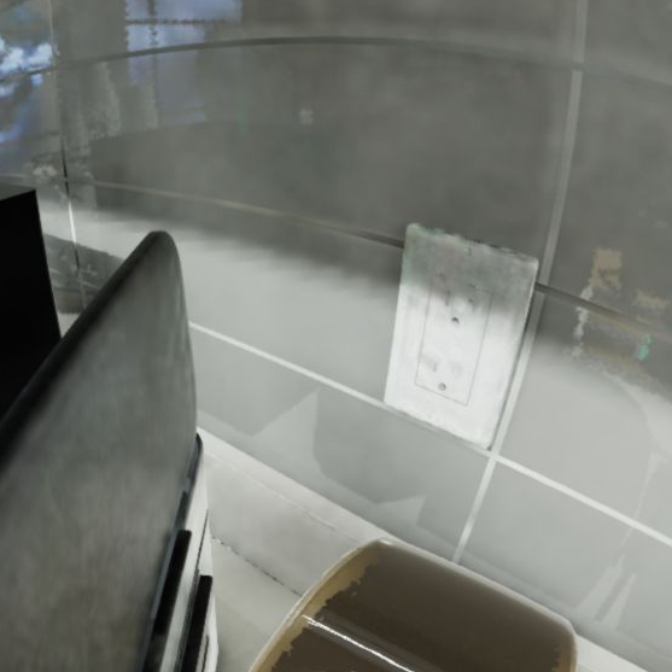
How much distance separates the camera from point 17,65?
a) 86.8 cm
b) 41.2 cm
b)
depth from camera for point 44,138
a) 9.6 cm
b) 20.3 cm
c) 42.9 cm
c)
Say the depth of point 326,386.
a) 35.0 cm
b) 17.4 cm
a)
Given point 432,397 and point 557,100, return the one farther from the camera.
a) point 432,397
b) point 557,100
a)
How far away from the viewer does point 551,144 sit?
a) 22.1 cm
b) 13.1 cm
a)
What's the distance between point 432,397 and point 60,425?
a) 45.1 cm
b) 22.0 cm
c) 92.4 cm
d) 10.8 cm
b)
What is the depth value of point 60,425?
a) 11.3 cm
b) 5.7 cm
c) 22.3 cm
a)
